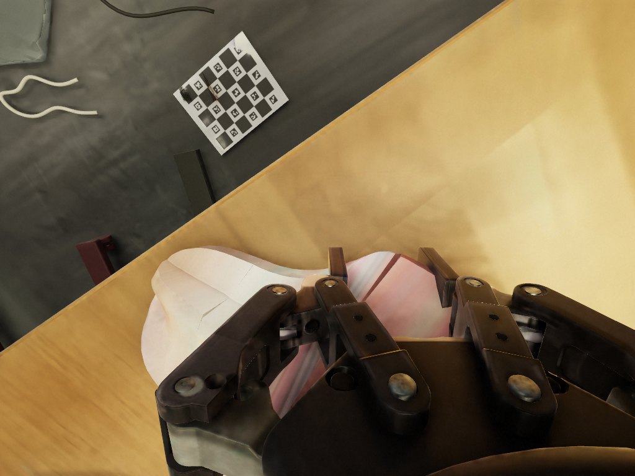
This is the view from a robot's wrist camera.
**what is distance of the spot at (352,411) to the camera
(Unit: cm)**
Approx. 7.2 cm.

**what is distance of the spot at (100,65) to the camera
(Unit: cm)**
Approx. 94.8 cm.

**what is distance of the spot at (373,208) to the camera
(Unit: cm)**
Approx. 17.4 cm.

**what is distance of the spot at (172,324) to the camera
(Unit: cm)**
Approx. 15.6 cm.

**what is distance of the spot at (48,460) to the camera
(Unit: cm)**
Approx. 24.6 cm.

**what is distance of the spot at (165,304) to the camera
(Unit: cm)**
Approx. 14.7 cm.

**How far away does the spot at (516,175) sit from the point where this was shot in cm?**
Approx. 16.7 cm.

